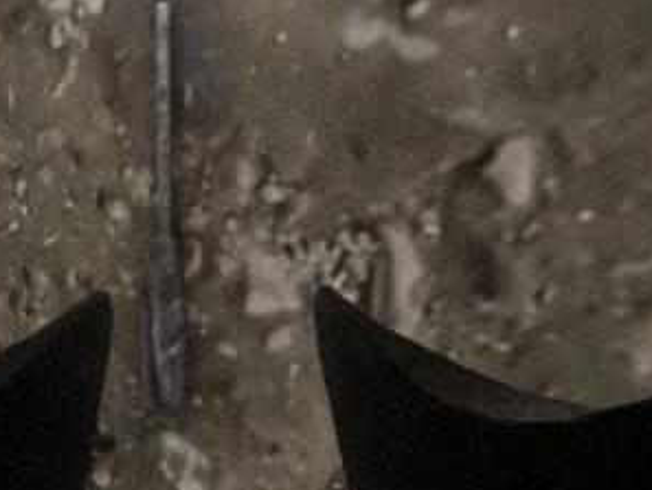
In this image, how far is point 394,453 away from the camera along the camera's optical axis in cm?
9.6

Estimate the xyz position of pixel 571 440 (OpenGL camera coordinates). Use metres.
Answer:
(0.018, -0.016, -0.053)

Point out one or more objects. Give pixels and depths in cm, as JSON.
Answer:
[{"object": "screwdriver", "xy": [167, 390], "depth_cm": 30.5}]

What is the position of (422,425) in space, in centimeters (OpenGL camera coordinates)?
(1.0, -2.5, -8.3)

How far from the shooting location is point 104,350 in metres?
0.132

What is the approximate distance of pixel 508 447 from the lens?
0.062 meters

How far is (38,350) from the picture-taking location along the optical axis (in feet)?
0.294

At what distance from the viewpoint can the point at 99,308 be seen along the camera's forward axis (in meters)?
0.128

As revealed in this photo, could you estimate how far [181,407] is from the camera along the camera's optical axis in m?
0.314

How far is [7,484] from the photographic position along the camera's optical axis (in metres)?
0.075

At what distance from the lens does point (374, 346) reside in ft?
0.342
